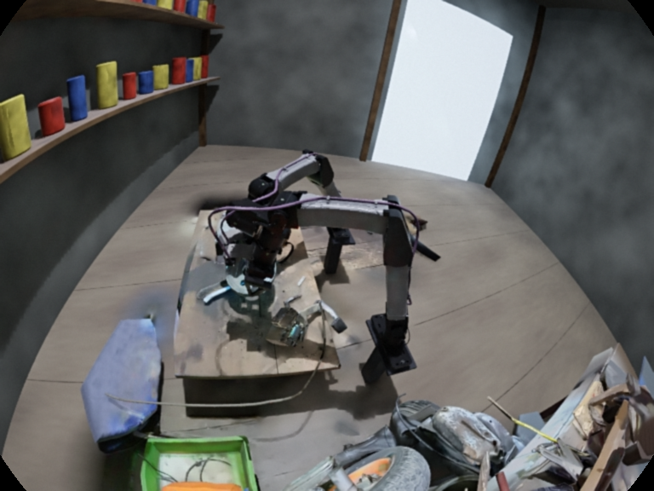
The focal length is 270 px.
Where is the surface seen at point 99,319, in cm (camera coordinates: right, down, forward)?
(-105.3, 34.0, 88.8)

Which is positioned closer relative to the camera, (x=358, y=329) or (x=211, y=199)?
(x=358, y=329)

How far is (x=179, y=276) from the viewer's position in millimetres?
1205

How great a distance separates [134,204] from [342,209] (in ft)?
5.81

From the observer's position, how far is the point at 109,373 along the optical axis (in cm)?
63.2

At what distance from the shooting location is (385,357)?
76.1cm

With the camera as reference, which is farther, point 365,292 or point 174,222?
point 174,222

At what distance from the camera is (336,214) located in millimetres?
524

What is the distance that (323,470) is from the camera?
490 millimetres

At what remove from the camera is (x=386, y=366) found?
0.74m

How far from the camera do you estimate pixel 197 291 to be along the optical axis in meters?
0.85

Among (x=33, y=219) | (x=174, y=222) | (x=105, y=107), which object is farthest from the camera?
(x=174, y=222)

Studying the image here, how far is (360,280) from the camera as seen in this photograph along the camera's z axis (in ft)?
4.60

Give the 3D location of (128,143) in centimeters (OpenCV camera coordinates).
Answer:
(-131.3, -67.2, 133.6)

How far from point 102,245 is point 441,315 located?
1.99m

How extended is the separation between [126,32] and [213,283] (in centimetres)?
161.5

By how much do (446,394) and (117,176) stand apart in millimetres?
2143
